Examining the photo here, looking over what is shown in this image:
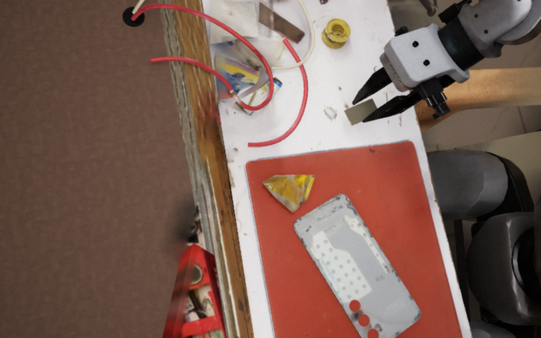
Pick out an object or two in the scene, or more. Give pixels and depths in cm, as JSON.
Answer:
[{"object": "red mat", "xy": [388, 198], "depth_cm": 60.0}, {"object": "yellow spool", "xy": [332, 40], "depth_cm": 62.3}, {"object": "looped red cable", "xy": [229, 86], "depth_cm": 57.9}, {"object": "brown metal strip", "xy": [265, 17], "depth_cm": 62.8}, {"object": "yellow packet", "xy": [289, 196], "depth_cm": 57.2}, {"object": "grey phone back cover", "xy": [339, 246], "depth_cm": 57.4}]

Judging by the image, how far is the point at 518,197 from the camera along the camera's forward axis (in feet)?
2.205

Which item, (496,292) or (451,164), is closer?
(496,292)

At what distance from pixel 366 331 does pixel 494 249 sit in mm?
198

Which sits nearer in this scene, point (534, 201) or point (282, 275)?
point (282, 275)

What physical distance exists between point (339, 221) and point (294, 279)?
81mm

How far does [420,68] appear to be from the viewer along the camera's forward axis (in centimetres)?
47.1

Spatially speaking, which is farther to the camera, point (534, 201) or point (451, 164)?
point (534, 201)

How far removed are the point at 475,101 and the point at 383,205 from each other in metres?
0.263

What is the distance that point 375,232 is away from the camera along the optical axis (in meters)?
0.587

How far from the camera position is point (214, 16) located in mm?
614

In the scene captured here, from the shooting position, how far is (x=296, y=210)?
577mm

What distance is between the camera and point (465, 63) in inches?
20.12

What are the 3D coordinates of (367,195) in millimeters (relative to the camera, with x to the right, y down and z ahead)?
(110, 30, 597)

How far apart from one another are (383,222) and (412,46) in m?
0.206

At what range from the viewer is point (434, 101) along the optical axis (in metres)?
0.475

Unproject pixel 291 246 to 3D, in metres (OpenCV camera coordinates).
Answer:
(0.023, 0.084, 0.566)

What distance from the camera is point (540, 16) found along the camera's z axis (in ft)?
1.519
